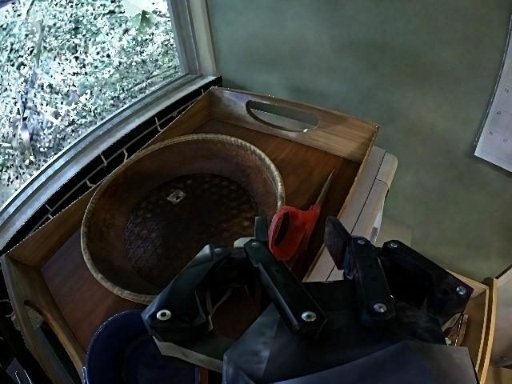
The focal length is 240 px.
how should the end effector move to reach the spot at (219,92), relative to itself
Use mm. Answer: I'd say 97 millimetres to the left, 128 millimetres up and 346 millimetres forward.
What left-right shift would put the TCP in line with the spot at (313,178) (mm)? Answer: Estimate: 58 millimetres to the right.
What's the camera depth reading for the spot at (201,190) (mm)? Answer: I'd say 337 millimetres.
